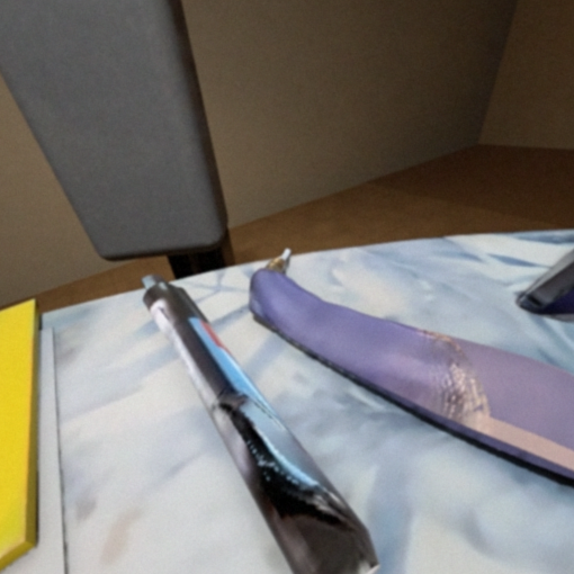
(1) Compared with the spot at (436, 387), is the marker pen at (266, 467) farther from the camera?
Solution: nope
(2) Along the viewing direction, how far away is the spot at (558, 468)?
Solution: 76 mm
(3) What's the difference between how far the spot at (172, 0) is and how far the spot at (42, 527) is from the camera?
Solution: 194 mm
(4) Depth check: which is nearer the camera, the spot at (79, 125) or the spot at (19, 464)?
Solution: the spot at (19, 464)
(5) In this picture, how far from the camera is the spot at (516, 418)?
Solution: 82 mm
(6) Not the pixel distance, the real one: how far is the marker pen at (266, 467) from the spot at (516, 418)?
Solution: 69 mm
